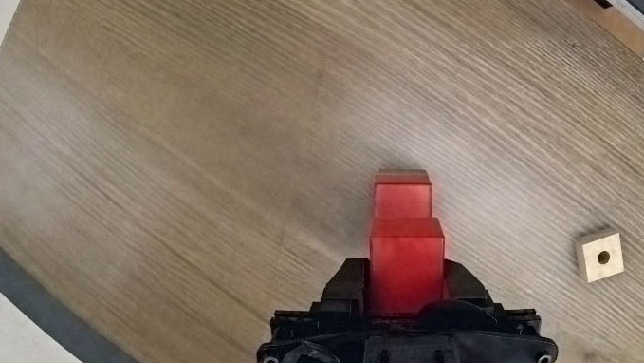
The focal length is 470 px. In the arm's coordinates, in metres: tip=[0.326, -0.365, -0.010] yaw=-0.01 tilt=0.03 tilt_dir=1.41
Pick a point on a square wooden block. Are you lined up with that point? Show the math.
Square wooden block: at (591, 249)
Spot straight below the gripper: (402, 255)
Error right in the image ≈ 0.130 m
Error up in the image ≈ -0.013 m
Image right, in the arm's axes = (cos(yaw), sin(yaw)) = (cos(-0.01), sin(-0.01)) = (1.000, -0.010)
Image up, in the arm's axes = (-sin(yaw), cos(yaw)) = (0.010, 1.000)
Move = error right * image right + error up * image up = 0.130 * (1.000, -0.010) + (-0.013) * (0.010, 1.000) = (0.130, -0.014) m
New position = tip + move = (0.326, -0.365) + (0.130, -0.014) = (0.456, -0.379) m
Distance to move = sqrt(0.130^2 + (-0.014)^2) = 0.131 m
Lined up (within 0.02 m)? 0.131 >= 0.02, so no
